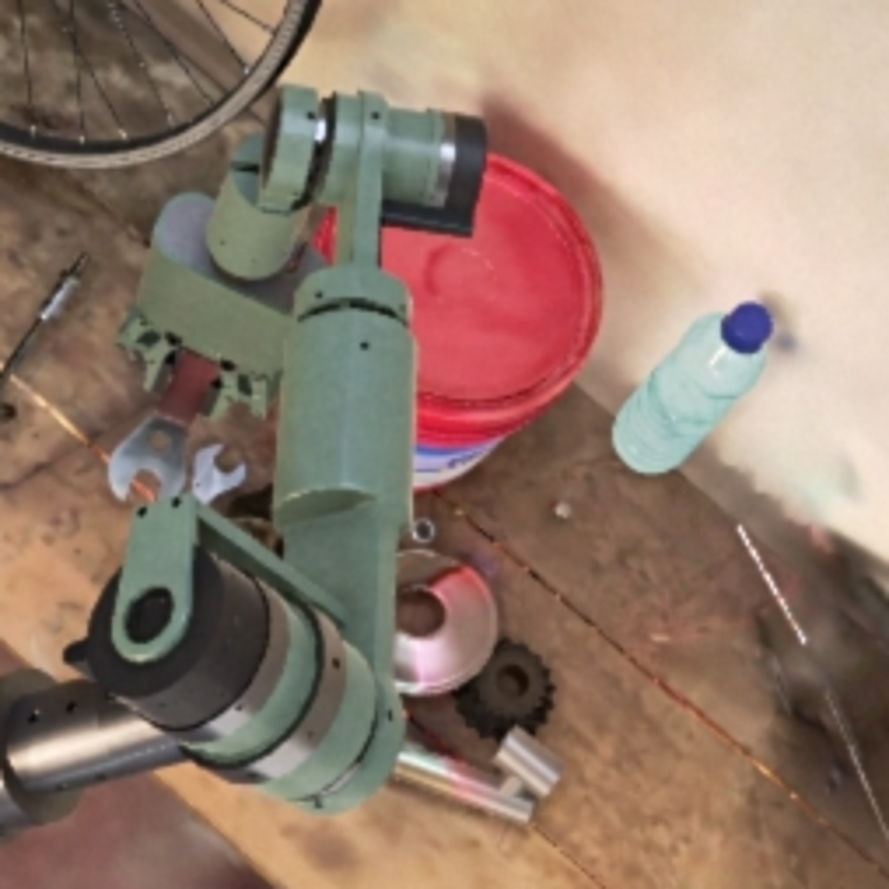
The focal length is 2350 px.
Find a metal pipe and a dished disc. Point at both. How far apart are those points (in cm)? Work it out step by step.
Metal pipe: at (484, 792), depth ≈ 157.3 cm
Dished disc: at (432, 673), depth ≈ 159.8 cm
Offset in the image plane ≈ 8.2 cm
Depth offset = 159.8 - 157.3 = 2.5 cm
Total distance = √(offset in the image plane² + depth offset²) = √(8.2² + 2.5²) = 8.6 cm
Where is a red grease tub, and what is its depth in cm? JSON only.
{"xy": [470, 439], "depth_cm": 154.4}
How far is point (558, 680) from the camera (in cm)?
164.3
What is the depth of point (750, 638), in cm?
168.8
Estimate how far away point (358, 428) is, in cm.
103.7
